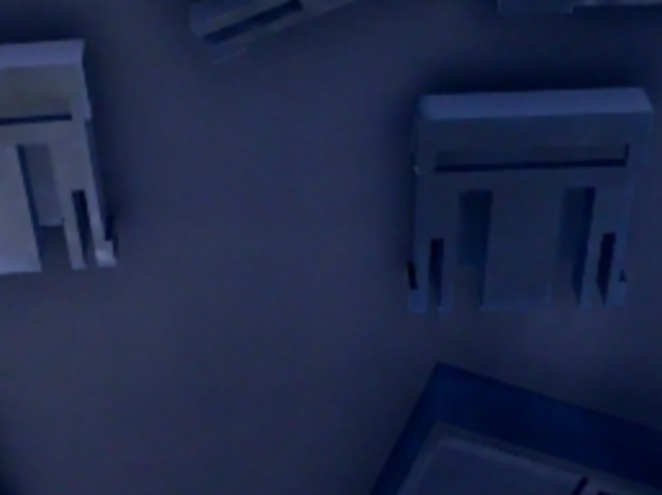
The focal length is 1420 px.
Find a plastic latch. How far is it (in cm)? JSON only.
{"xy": [519, 214], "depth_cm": 11.7}
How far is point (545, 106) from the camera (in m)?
0.112
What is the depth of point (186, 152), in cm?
11.8
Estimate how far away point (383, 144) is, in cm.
11.8
